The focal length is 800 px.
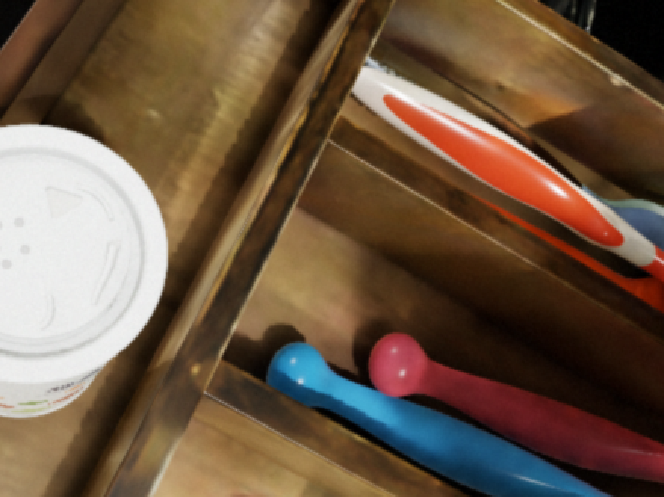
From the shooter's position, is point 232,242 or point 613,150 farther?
point 613,150

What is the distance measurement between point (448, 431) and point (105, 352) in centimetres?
12.9

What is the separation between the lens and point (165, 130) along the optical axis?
22.9 cm

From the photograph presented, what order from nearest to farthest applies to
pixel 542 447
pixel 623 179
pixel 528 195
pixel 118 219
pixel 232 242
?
1. pixel 118 219
2. pixel 232 242
3. pixel 542 447
4. pixel 528 195
5. pixel 623 179

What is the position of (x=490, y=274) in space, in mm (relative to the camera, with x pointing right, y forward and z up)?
(44, 227, -7)

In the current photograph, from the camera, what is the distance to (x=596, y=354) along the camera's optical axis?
0.803 feet

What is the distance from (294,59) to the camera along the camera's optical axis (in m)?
0.252

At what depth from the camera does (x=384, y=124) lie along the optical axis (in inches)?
10.17

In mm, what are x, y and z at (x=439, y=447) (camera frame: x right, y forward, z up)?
(29, 224, -55)

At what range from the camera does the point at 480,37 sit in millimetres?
249

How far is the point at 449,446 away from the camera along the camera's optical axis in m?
0.226

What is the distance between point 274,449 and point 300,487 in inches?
1.08

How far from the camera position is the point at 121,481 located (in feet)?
0.528

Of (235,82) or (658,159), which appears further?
(658,159)

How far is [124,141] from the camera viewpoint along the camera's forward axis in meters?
0.223

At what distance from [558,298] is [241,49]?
11.9cm

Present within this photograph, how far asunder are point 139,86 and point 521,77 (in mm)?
119
